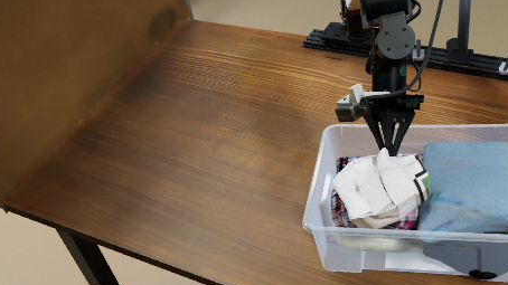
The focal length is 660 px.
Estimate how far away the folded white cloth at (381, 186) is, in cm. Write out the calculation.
True size ≈ 14.7 cm
Endpoints: (345, 206), (423, 165)
Size in the image = √((423 - 345)² + (206 - 165)²) = 88 px
Distance = focal length × true size / size in the image = 660 × 14.7 / 88 = 110.2 cm
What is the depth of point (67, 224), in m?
1.421
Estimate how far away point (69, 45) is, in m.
1.601
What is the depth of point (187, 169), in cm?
147.4
